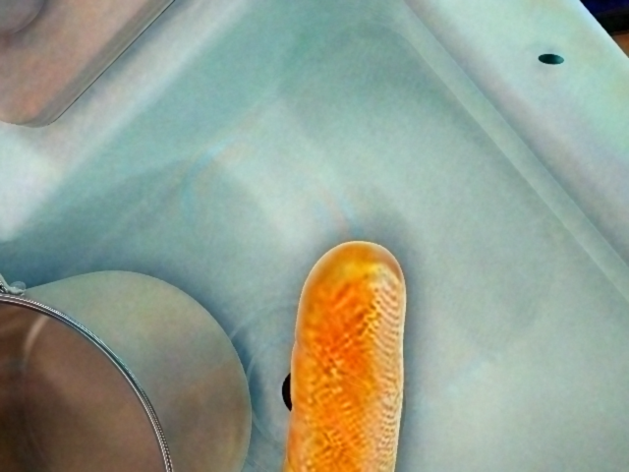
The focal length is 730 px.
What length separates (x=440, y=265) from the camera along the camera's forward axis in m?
0.219

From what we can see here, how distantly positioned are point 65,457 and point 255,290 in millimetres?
92

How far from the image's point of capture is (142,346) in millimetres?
191

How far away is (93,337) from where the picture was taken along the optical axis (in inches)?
6.88

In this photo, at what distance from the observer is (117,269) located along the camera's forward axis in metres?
0.248

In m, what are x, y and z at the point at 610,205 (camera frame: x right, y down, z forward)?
(0.061, -0.006, 0.151)

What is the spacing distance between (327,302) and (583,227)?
6.9cm

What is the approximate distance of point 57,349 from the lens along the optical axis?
0.828 ft

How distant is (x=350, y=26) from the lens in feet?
0.707

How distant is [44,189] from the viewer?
0.612ft

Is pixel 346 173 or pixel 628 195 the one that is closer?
pixel 628 195

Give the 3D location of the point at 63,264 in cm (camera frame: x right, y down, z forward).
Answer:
(-8.1, 0.9, 23.7)

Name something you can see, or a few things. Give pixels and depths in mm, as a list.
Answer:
- orange brown bread roll [368, 282]: 200 mm

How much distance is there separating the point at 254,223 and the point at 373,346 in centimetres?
6.0

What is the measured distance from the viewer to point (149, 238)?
0.244 meters

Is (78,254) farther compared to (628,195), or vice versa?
(78,254)

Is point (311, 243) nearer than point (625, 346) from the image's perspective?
No
